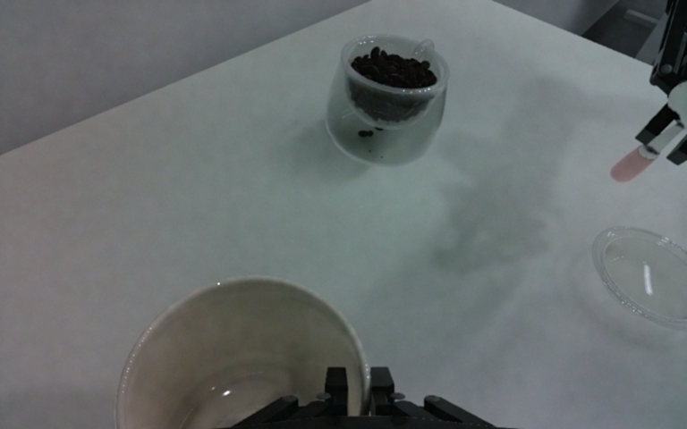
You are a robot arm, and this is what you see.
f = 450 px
The actual distance between point (619, 309) and the clear glass saucer at (635, 256) is close to 2.3 inches.
Relative to the camera, point (114, 232) sits at a depth of 12.5 inches.
From where the picture was taken, the clear glass saucer at (635, 256) is about 14.2 inches away.
The depth of point (84, 22) is 14.5 inches.
Point (321, 339) and point (84, 22) sit about 13.5 inches from each other.
The depth of point (7, 104) minus the depth of point (321, 339) comes out to 6.5 inches.
Seen from the camera, point (9, 312) lies at a depth of 10.6 inches.
Seen from the camera, point (220, 116) lies at a depth of 16.5 inches.
